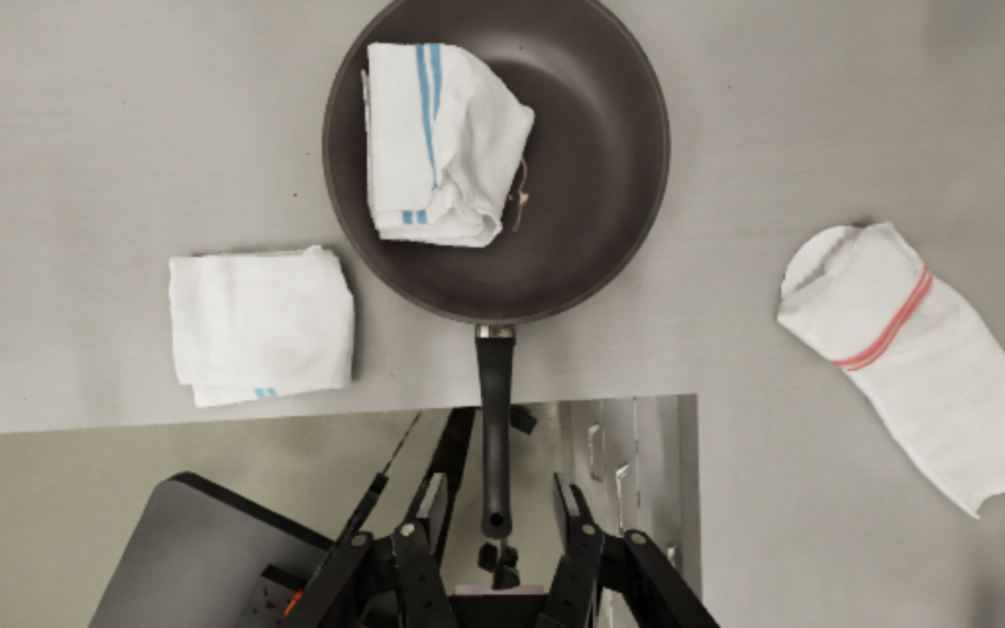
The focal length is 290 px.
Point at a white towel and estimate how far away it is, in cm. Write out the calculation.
Location: (866, 313)
Edge pixels: (869, 400), (969, 306)
Apparent size = √((969 − 869)² + (400 − 306)²) = 137 px
True size ≈ 14.2 cm
Distance = focal length × true size / apparent size = 290 × 14.2 / 137 = 30.1 cm
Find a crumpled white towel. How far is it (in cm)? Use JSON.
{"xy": [436, 152], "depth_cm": 23.2}
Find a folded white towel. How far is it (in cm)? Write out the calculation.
Location: (258, 307)
Edge pixels: (173, 333), (352, 318)
Apparent size = √((352 − 173)² + (333 − 318)²) = 180 px
True size ≈ 18.9 cm
Distance = focal length × true size / apparent size = 290 × 18.9 / 180 = 30.4 cm
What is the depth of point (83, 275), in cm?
32.4
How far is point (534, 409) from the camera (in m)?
1.276
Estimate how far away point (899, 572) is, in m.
0.343
